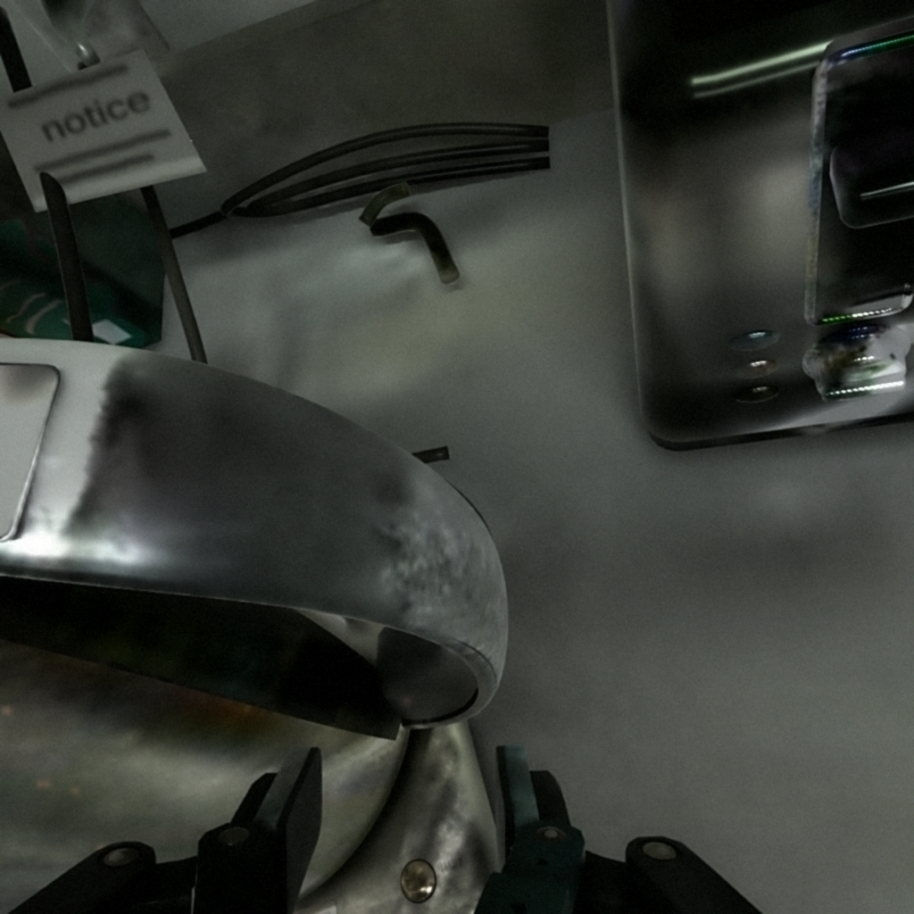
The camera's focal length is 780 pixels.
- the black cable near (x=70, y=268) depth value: 32.4 cm
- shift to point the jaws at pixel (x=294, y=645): left by 3.7 cm; up by 1.9 cm
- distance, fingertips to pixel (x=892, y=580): 19.2 cm
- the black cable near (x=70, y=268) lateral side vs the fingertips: left
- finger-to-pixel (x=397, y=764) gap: 9.8 cm
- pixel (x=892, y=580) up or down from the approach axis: up
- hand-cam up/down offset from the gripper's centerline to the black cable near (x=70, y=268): up by 14.7 cm
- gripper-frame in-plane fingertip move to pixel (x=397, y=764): left by 1.0 cm; down by 3.8 cm
